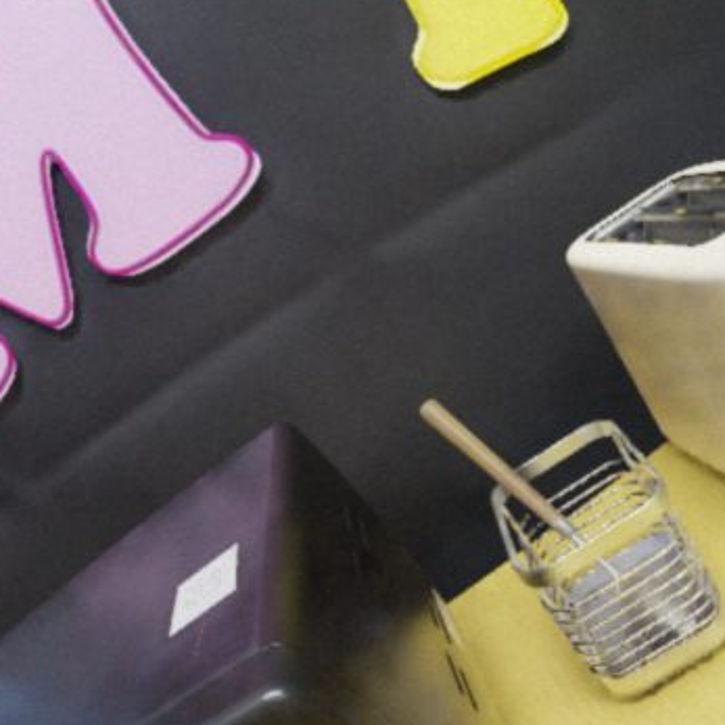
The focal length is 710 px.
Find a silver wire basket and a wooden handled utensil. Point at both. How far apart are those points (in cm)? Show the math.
Silver wire basket: pixel (606, 627), depth ~ 38.1 cm
Wooden handled utensil: pixel (544, 508), depth ~ 36.2 cm
Difference in the image plane ~ 8.1 cm
Depth difference = 38.1 - 36.2 = 1.9 cm
Distance = sqrt(difference in the image plane**2 + depth difference**2) = sqrt(8.1**2 + 1.9**2) = 8.3 cm
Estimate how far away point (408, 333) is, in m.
0.593
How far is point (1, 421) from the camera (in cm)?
50.2
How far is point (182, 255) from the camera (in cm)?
51.4
